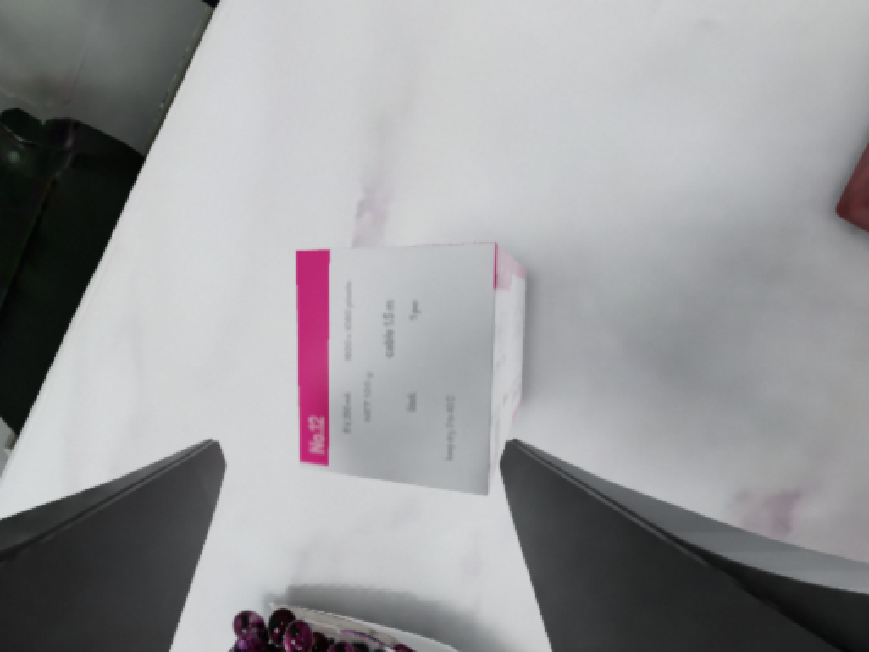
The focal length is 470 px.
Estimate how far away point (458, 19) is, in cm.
24.6
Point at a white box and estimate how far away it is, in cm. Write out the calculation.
Location: (390, 373)
Endpoints: (410, 245), (410, 484)
Size in pixels = 484 - 245 = 239 px
Actual size ~ 7.6 cm
Depth = focal length * actual size / size in pixels = 470 * 7.6 / 239 = 14.9 cm
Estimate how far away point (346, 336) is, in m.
0.153
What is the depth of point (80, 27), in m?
0.886
